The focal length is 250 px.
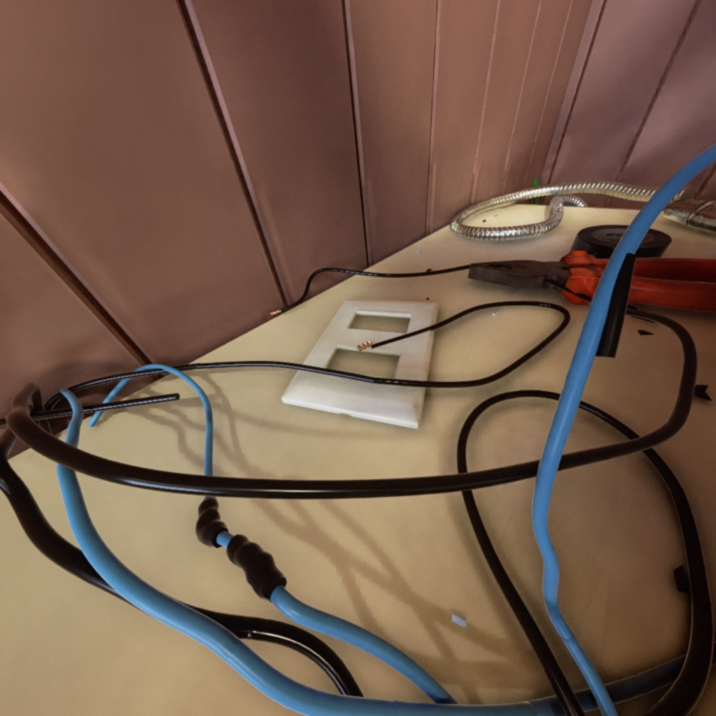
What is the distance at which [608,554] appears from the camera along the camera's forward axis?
3.41 inches

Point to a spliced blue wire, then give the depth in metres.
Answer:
(262, 563), 0.057 metres

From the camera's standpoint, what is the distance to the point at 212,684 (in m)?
0.08

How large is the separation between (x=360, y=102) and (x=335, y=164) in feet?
0.17

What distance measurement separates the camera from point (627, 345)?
6.15 inches

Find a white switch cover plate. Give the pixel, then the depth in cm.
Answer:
(412,359), 15.8 cm

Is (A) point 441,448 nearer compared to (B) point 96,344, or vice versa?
(A) point 441,448

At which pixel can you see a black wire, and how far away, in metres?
(696, 670), 0.064 metres

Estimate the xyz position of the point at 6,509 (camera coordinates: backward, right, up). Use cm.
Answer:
(-12.5, -17.2, -7.4)

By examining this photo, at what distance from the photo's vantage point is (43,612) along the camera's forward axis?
3.67 inches

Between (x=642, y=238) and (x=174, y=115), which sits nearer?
(x=642, y=238)

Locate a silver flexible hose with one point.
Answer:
(579,187)

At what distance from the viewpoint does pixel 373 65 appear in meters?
0.20

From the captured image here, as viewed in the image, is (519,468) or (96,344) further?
(96,344)

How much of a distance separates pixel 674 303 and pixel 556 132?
22.23 inches

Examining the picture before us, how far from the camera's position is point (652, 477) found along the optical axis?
10.2cm

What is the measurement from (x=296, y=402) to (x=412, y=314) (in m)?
0.11

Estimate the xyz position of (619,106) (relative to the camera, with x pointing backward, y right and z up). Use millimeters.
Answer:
(-440, 451, 434)

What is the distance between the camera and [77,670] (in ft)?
0.27

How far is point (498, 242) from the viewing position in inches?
11.90

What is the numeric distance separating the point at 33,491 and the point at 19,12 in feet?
0.69
